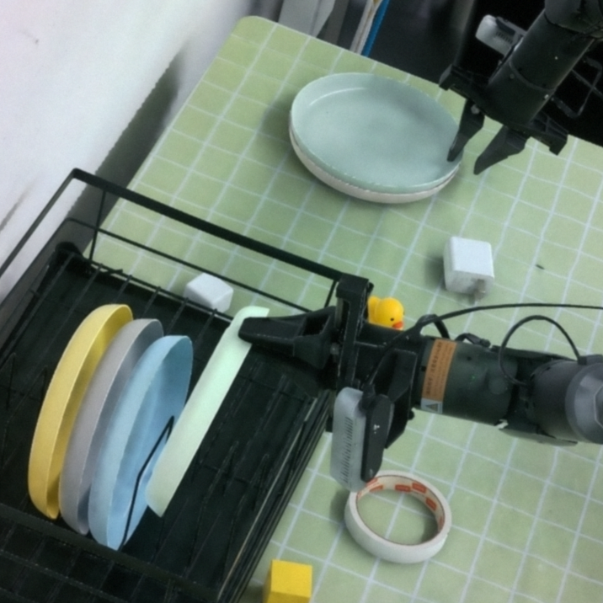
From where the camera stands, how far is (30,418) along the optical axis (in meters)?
1.89

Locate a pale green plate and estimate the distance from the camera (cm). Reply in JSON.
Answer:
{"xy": [337, 131], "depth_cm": 227.2}

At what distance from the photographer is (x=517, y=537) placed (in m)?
1.93

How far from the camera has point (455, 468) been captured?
1.97m

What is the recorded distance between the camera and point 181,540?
182.4 cm

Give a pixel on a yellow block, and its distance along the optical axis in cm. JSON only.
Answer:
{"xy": [287, 578], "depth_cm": 179.0}

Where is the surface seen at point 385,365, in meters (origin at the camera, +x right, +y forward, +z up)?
(0.062, 1.613, -0.048)

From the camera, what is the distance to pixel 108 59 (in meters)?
2.12

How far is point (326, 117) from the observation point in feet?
7.50

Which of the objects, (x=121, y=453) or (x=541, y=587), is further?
(x=541, y=587)

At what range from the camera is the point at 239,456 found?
6.263ft

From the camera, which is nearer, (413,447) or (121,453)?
(121,453)

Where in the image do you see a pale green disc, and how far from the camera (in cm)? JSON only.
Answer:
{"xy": [173, 469], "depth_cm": 164.4}

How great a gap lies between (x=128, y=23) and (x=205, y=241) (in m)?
0.23

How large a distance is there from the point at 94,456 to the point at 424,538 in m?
0.30

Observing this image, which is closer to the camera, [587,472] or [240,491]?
[240,491]

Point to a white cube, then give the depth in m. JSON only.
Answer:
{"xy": [472, 269], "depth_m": 2.136}

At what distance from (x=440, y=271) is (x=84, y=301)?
37.3 cm

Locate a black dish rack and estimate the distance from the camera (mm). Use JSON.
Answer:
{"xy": [197, 590], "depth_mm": 1644}

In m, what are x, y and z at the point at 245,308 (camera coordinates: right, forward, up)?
(-0.044, 1.705, -0.006)

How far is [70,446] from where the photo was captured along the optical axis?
1.70 m

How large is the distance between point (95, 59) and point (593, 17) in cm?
47.3
